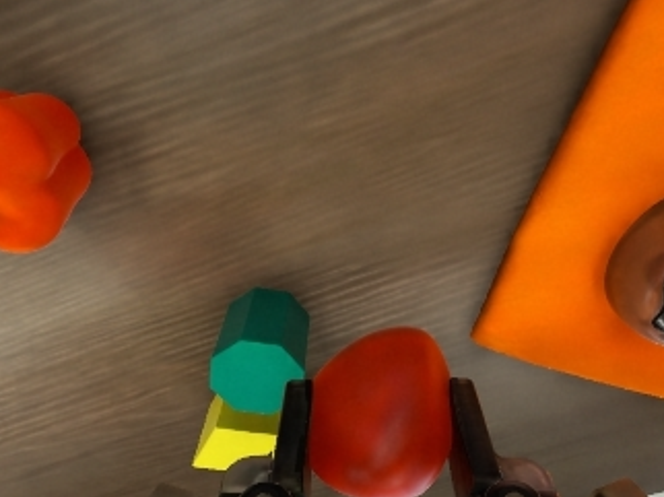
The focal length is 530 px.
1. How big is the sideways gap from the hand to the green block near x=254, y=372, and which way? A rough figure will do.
5 cm to the left.
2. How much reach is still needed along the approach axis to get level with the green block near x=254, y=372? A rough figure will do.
Approximately 5 cm.
